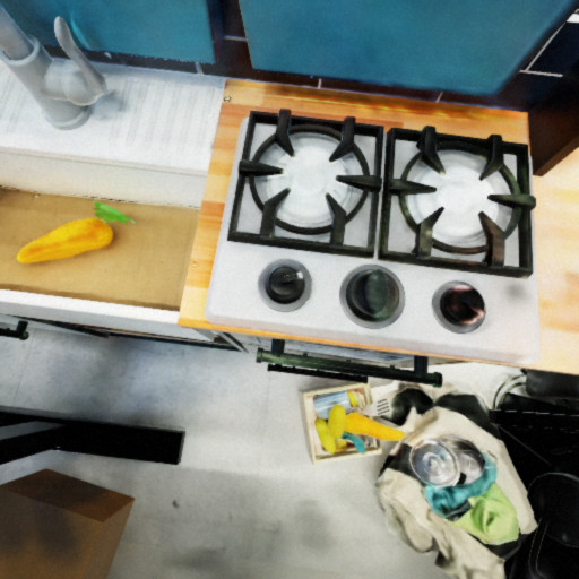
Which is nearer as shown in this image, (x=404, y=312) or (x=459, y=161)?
(x=404, y=312)

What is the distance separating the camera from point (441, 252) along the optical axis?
33.1cm

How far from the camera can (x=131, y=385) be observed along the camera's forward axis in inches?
33.53

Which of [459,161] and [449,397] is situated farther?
[449,397]

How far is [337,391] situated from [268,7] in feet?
2.098

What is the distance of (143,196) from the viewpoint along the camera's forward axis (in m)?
0.442

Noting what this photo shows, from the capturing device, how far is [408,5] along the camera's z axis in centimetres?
25.9

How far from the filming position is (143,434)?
31.18 inches

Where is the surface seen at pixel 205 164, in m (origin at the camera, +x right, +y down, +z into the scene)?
(-0.088, -0.130, 0.366)

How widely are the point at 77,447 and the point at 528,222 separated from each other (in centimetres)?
93.0

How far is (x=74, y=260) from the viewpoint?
429mm

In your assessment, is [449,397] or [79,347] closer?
[449,397]

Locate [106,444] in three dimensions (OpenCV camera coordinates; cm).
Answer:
(-40.8, 34.8, 78.6)

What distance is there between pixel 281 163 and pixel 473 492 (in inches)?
27.42

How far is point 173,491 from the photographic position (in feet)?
2.605

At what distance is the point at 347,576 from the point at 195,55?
0.960m

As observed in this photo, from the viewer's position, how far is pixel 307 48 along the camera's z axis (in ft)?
1.002
